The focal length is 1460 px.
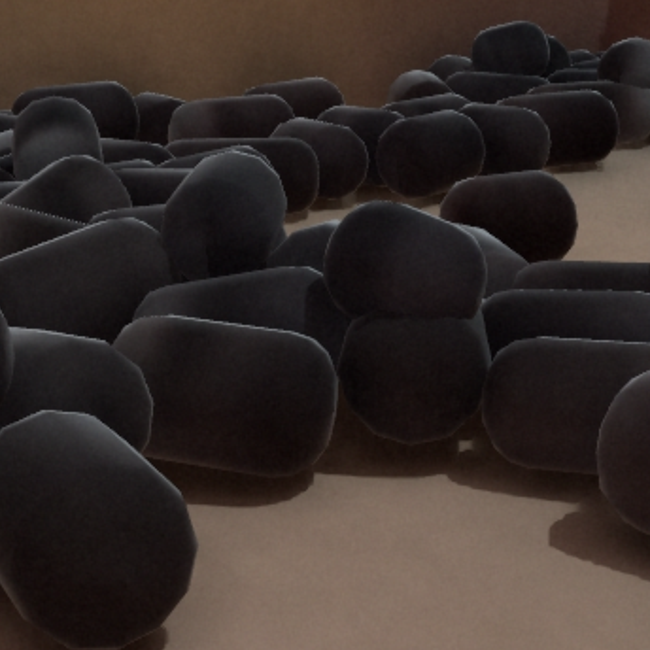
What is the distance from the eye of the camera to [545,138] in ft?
0.939

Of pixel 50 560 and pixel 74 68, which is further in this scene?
pixel 74 68

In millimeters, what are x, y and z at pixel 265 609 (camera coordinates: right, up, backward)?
(-5, -24, -125)

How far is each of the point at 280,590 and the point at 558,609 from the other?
0.077 feet

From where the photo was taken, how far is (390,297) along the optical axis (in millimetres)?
149

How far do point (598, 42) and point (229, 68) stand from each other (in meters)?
0.110

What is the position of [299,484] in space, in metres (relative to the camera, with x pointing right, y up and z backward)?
(-0.003, -0.016, -0.150)

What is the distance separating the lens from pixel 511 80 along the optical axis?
13.18 inches

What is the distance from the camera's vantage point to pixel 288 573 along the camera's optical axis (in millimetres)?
131

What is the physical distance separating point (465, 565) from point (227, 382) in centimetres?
2.9

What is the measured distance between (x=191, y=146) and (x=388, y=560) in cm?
14.2

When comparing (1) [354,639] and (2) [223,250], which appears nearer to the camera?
(1) [354,639]

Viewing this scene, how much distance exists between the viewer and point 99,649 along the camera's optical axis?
0.116m

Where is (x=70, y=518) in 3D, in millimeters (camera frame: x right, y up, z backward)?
(-19, -15, -111)

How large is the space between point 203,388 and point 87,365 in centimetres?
1.4

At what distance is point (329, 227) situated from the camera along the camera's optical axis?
0.172 metres

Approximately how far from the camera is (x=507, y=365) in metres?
0.148

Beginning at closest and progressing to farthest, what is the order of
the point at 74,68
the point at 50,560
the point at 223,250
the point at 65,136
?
the point at 50,560, the point at 223,250, the point at 65,136, the point at 74,68

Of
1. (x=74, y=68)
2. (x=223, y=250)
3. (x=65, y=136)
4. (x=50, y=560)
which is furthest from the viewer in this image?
(x=74, y=68)

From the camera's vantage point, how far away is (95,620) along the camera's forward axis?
112 mm

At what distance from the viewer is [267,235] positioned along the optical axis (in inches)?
6.56

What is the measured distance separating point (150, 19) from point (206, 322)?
18.9 cm
